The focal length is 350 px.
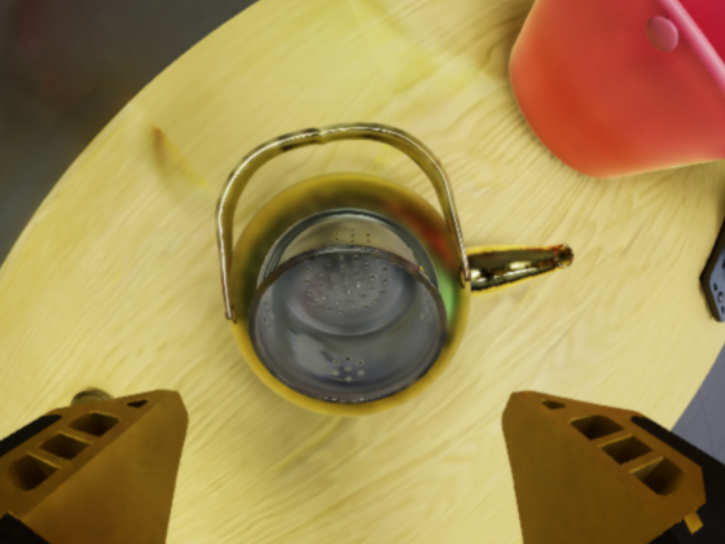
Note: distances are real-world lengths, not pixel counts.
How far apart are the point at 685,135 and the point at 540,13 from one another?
0.120 meters

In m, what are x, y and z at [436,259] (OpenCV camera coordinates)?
(0.033, -0.005, 0.149)

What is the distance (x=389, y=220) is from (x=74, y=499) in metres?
0.142

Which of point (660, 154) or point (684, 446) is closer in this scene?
point (684, 446)

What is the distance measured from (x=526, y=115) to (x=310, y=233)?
212 millimetres

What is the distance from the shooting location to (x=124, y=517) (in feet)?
0.168

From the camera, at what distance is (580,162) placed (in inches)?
8.79

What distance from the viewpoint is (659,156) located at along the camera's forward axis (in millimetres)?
153

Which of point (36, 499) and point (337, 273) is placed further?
point (337, 273)

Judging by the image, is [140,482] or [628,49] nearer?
[140,482]

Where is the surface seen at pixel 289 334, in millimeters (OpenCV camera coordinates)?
(-33, 29, 154)

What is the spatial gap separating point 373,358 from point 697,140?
0.696 feet

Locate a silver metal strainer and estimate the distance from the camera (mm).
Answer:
(385, 325), 173 mm

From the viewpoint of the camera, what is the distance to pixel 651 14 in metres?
0.082

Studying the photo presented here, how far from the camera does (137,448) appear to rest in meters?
0.062

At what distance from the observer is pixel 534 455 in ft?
0.240

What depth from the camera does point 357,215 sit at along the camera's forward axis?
0.488ft

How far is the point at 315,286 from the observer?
163 millimetres
